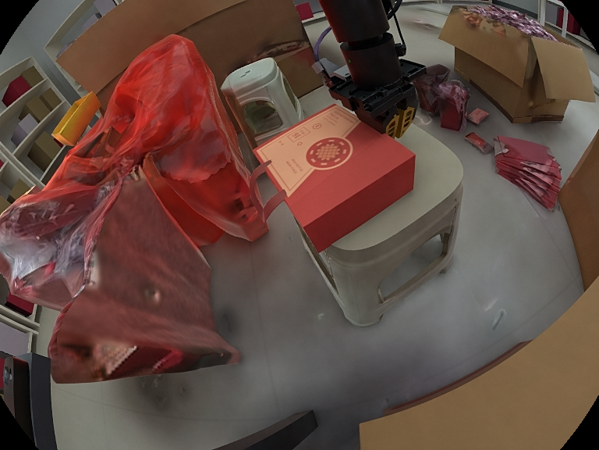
The large red plastic bag located at (167,119) is at a depth of 396 mm.
When the red gift box located at (333,176) and point (235,63) are compared by camera distance, the farther is point (235,63).
The range from the camera to the flat red gift bags located at (519,151) is 481 mm.
From the camera's viewpoint, the farther of point (116,205) and the pale plastic stool located at (254,87) is the pale plastic stool located at (254,87).
Point (172,48) is at a depth of 384 mm.
The direct distance between the flat red gift bags located at (519,151) and the large red plastic bag located at (167,119) works out to 951 mm.
The depth of point (470,392) is 79 mm.
The z-distance from the camera to point (190,26) is 616 mm.
